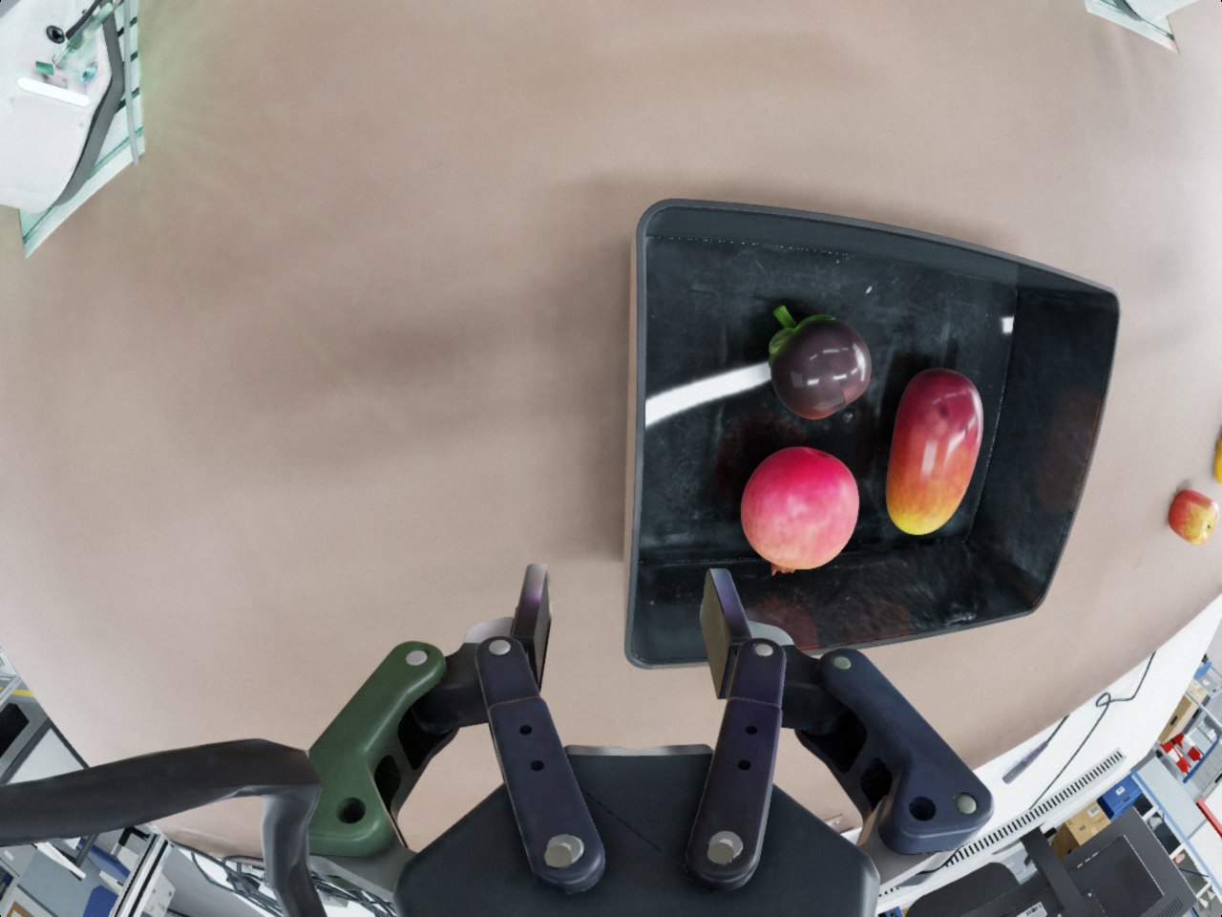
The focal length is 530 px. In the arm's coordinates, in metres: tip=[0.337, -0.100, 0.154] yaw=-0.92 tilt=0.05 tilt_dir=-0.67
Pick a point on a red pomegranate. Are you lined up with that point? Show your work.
Red pomegranate: at (800, 485)
Where the gripper would land: (602, 420)
Error right in the picture ≈ 0.111 m
Error up in the picture ≈ -0.021 m
Picture right, in the arm's axes = (cos(yaw), sin(yaw)) = (cos(-0.92), sin(-0.92)) = (0.606, -0.796)
Picture up, in the arm's axes = (-sin(yaw), cos(yaw)) = (0.796, 0.606)
Move = error right × picture right + error up × picture up = 0.111 × (0.606, -0.796) + (-0.021) × (0.796, 0.606) = (0.051, -0.101) m
Goal = tip + move = (0.337, -0.100) + (0.051, -0.101) = (0.388, -0.201) m
Length of the move = √(0.051² + (-0.101)²) = 0.113 m
Lined up (within 0.02 m)? 0.113 ≥ 0.02, so no
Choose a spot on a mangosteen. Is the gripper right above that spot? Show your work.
Mangosteen: at (835, 355)
Where the gripper would land: (602, 420)
Error right in the picture ≈ 0.125 m
Error up in the picture ≈ 0.055 m
Picture right, in the arm's axes = (cos(yaw), sin(yaw)) = (cos(-0.92), sin(-0.92)) = (0.606, -0.796)
Picture up, in the arm's axes = (-sin(yaw), cos(yaw)) = (0.796, 0.606)
Move = error right × picture right + error up × picture up = 0.125 × (0.606, -0.796) + 0.055 × (0.796, 0.606) = (0.120, -0.066) m
Goal = tip + move = (0.337, -0.100) + (0.120, -0.066) = (0.457, -0.166) m
Length of the move = √(0.120² + (-0.066)²) = 0.137 m
Lined up (within 0.02 m)? 0.137 ≥ 0.02, so no
